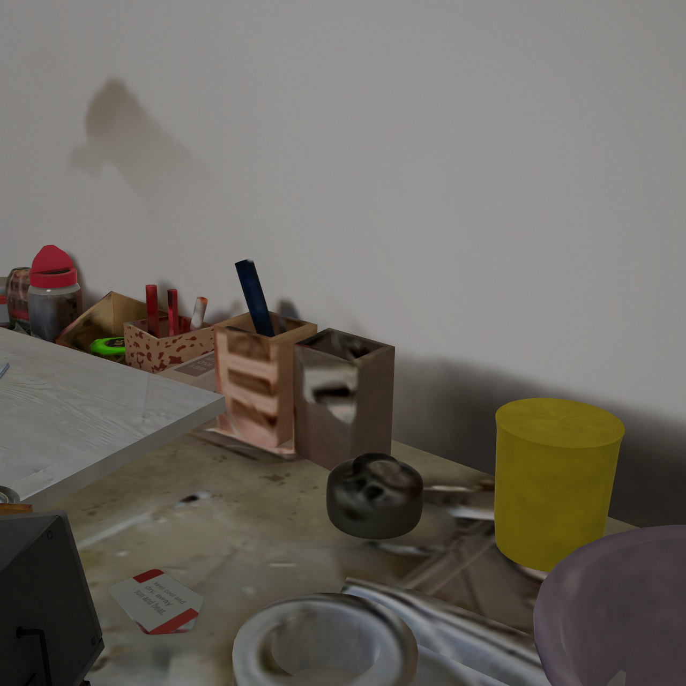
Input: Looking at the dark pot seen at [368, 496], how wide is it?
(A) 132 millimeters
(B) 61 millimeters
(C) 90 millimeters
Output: (C)
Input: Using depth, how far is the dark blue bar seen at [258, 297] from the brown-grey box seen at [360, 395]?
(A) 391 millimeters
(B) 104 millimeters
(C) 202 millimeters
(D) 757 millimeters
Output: (C)
